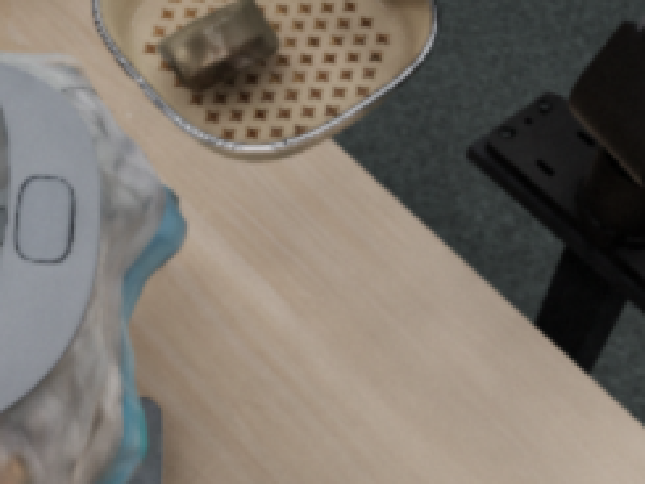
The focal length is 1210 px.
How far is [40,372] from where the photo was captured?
444 mm

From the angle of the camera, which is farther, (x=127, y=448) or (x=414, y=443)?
(x=414, y=443)

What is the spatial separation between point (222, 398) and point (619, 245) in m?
0.268

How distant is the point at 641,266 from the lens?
758mm

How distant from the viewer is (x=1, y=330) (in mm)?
446

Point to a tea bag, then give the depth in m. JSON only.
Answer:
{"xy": [243, 40], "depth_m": 0.535}

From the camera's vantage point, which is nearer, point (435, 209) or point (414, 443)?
point (414, 443)

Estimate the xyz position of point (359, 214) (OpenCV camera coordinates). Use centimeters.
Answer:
(2.4, -1.8, 79.5)

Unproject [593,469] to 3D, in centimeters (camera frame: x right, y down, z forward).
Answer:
(15.8, 13.3, 70.1)

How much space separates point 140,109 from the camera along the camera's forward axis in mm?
836

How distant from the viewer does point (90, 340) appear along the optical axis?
18.76 inches

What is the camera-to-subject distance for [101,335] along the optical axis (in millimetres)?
495

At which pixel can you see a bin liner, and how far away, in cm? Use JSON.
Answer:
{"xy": [85, 409], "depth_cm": 48.5}

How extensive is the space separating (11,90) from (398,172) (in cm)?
115.4

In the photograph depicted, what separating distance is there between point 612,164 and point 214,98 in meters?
0.273

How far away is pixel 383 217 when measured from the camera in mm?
795

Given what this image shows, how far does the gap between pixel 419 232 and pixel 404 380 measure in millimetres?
110

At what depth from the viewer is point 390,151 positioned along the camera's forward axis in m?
1.661
